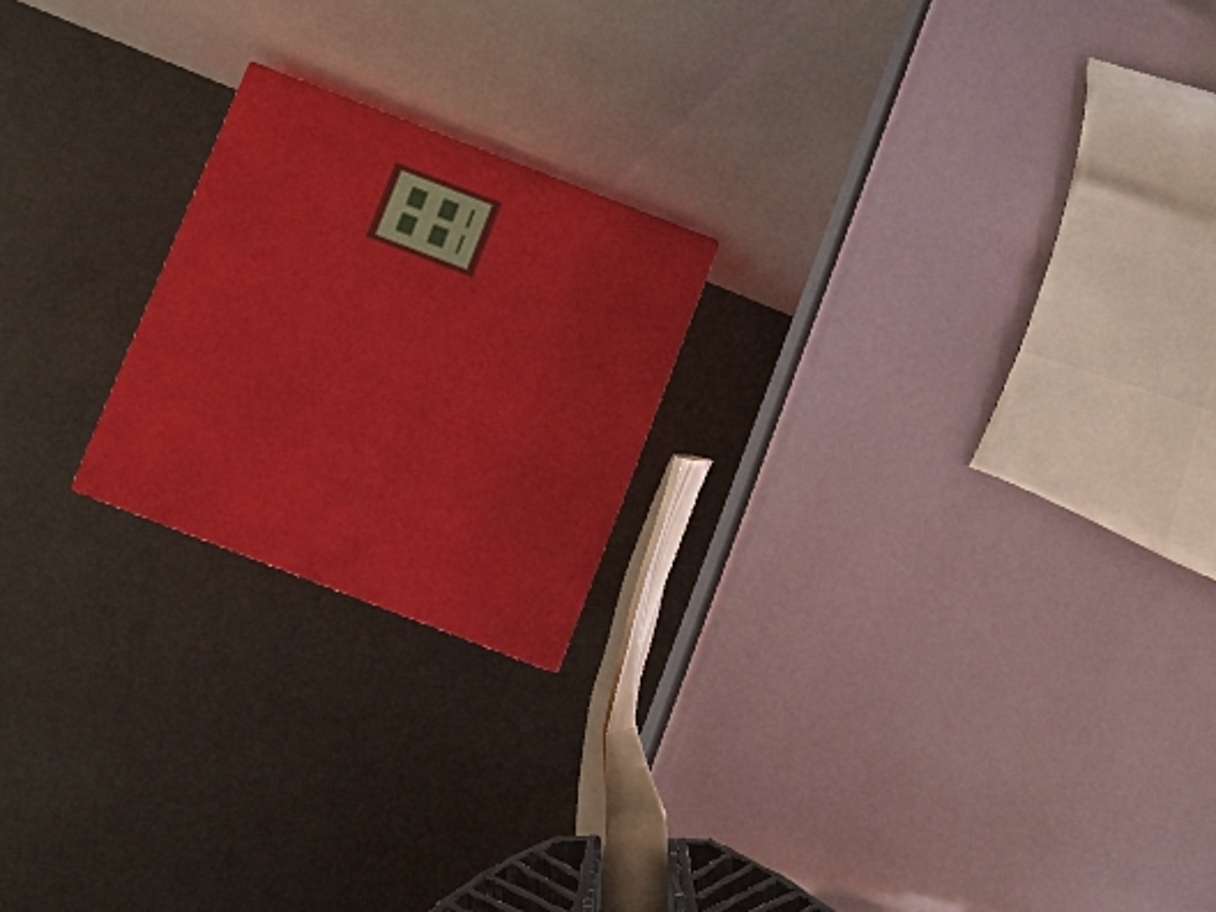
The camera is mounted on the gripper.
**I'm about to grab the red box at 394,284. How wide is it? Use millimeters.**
about 309 millimeters

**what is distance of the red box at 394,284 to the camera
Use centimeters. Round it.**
about 87 centimeters

